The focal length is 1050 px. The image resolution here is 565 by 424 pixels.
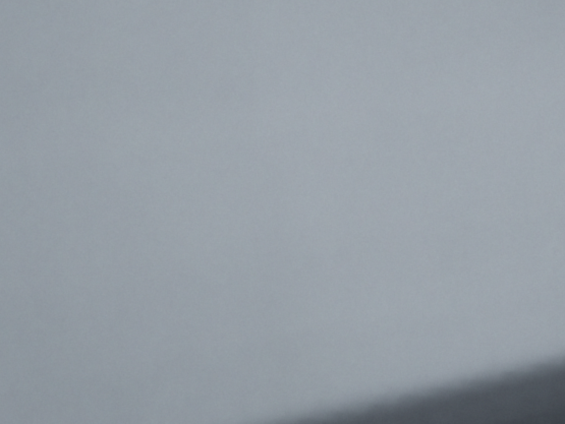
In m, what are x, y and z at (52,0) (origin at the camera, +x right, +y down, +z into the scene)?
(-0.030, -0.028, 0.136)

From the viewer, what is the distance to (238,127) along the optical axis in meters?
0.15

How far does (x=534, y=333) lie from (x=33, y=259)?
0.08 metres

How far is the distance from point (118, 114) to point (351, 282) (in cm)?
4.5

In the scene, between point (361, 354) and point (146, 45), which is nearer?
point (146, 45)

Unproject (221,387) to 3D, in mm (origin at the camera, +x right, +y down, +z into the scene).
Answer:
(-9, 26, 157)

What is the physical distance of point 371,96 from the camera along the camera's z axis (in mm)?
155

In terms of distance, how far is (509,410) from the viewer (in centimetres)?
17.6

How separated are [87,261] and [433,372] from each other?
0.196ft

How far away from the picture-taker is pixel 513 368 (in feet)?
0.57

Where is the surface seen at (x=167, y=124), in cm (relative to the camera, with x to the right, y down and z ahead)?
(-1.6, -1.2, 14.5)

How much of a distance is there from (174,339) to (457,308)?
47 millimetres

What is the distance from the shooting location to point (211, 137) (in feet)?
0.48

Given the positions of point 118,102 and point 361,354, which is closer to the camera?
point 118,102

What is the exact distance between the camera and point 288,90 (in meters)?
0.15

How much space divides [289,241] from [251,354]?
1.8 centimetres

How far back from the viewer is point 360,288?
0.529 ft

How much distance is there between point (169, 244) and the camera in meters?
0.15

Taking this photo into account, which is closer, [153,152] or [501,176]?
[153,152]

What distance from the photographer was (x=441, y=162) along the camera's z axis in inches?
6.37
